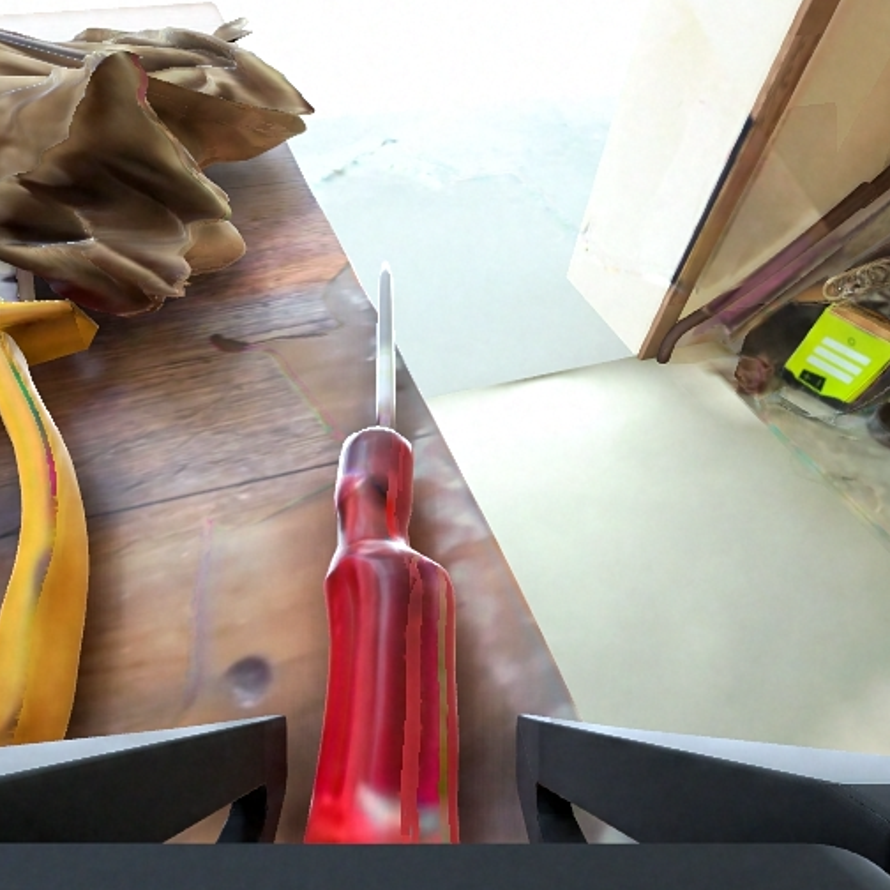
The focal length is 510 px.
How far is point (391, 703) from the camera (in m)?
0.089
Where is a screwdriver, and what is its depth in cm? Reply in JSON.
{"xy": [378, 648], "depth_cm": 9.5}
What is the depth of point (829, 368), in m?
1.212
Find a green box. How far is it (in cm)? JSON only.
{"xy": [855, 350], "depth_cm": 115.0}
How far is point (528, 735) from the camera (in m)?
0.090
